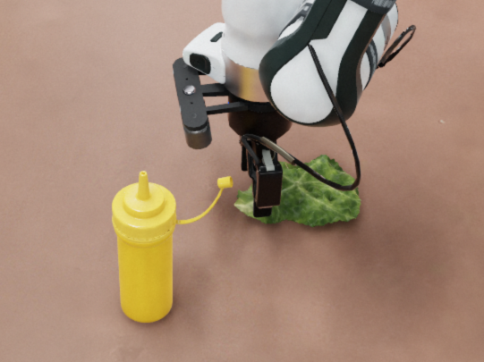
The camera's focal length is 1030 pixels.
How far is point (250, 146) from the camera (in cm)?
115.1
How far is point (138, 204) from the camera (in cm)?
104.2
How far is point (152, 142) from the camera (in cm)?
136.5
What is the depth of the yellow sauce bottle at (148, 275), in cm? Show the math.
Real size ≈ 5.8 cm
Edges: (119, 276), (172, 275)
Apparent size = √((172 - 119)² + (276 - 275)²) = 53 px
Depth = focal length × real size / apparent size = 1030 × 5.8 / 53 = 112.7 cm
